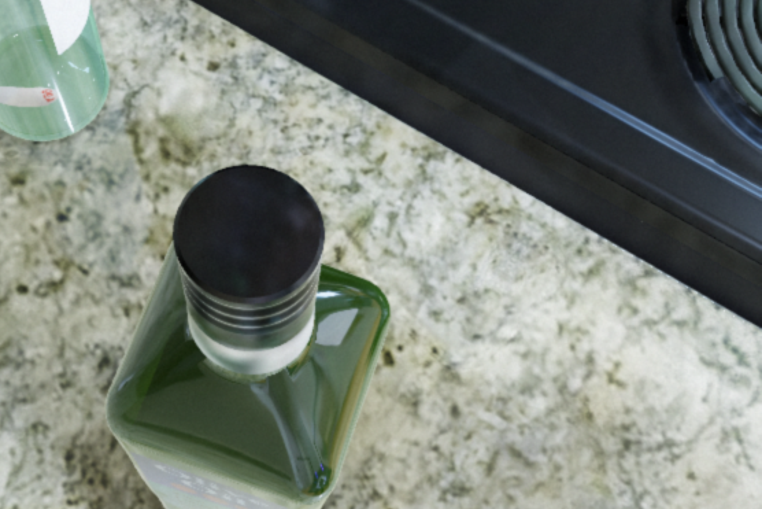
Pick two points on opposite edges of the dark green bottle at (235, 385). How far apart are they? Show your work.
Real size ≈ 6.8 cm
Endpoints: (127, 347), (354, 427)
Size in the image = √((354 - 127)² + (427 - 347)²) = 241 px
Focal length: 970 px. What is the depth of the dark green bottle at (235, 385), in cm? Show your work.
Distance from the camera = focal length · real size / size in the image = 970 · 6.8 / 241 = 27.4 cm
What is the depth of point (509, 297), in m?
0.529
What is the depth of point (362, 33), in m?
0.511
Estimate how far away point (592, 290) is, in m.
0.533
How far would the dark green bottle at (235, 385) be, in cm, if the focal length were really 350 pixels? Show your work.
Distance from the camera = focal length · real size / size in the image = 350 · 6.8 / 241 = 9.9 cm
